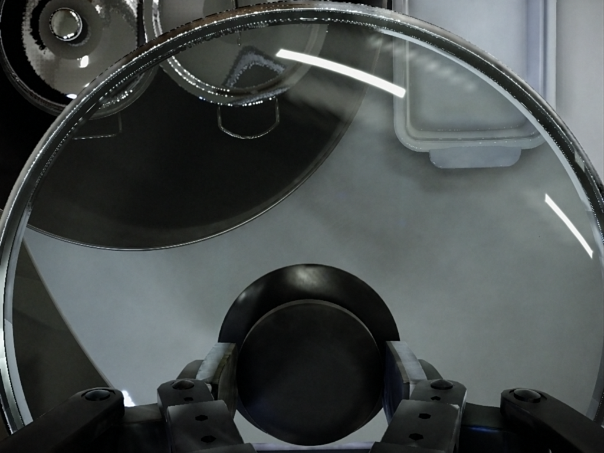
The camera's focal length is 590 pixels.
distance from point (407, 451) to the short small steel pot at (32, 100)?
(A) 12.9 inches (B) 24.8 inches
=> A
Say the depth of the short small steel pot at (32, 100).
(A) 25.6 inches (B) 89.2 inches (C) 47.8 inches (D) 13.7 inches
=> D
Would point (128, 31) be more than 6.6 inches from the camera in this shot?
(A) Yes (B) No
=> A
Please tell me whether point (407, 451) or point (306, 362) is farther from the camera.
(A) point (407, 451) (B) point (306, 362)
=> B
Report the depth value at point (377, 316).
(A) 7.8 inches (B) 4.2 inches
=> A
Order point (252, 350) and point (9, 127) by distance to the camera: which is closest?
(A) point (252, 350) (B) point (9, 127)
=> A
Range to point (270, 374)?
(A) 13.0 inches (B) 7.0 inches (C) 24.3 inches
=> B
